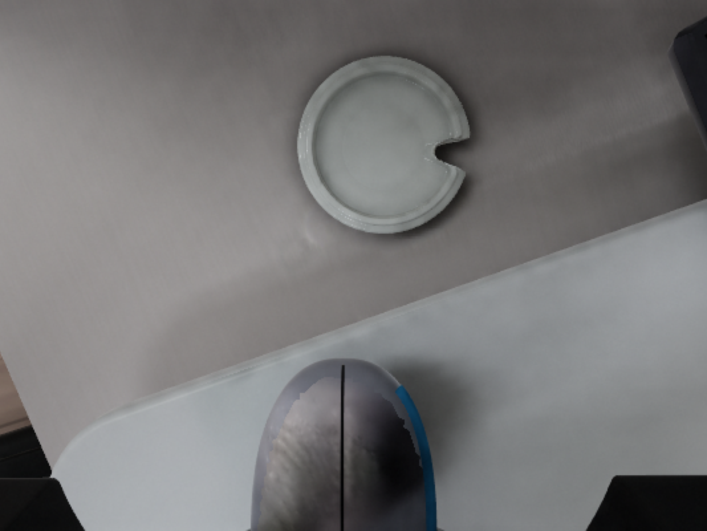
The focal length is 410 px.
1. Tell me how far into the scene the point at (137, 459) sits, measured from the camera. Answer in centimetres. Round it.
Roughly 18 cm from the viewpoint.
2. Tell me how far into the scene the point at (435, 421) sits, measured from the camera. Answer in centimetres. Round it.
Roughly 18 cm from the viewpoint.
3. Tell me how far into the scene the point at (254, 453) sits, measured from the camera. Answer in centimetres. Round it.
Roughly 18 cm from the viewpoint.
4. Tell me how far into the scene the point at (506, 490) sits, measured from the camera. Answer in centimetres. Round it.
Roughly 18 cm from the viewpoint.
